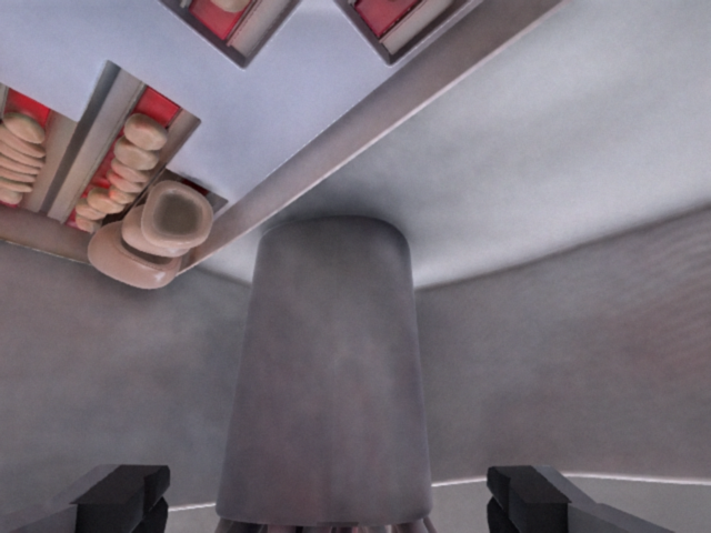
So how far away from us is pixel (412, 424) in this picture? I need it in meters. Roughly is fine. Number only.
0.10
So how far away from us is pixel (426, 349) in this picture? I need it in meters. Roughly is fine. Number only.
0.18
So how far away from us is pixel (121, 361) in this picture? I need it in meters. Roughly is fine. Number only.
0.13
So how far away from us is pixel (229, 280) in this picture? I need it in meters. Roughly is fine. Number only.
0.18
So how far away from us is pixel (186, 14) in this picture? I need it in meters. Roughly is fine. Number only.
0.06
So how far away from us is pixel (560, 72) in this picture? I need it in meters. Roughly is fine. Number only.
0.08
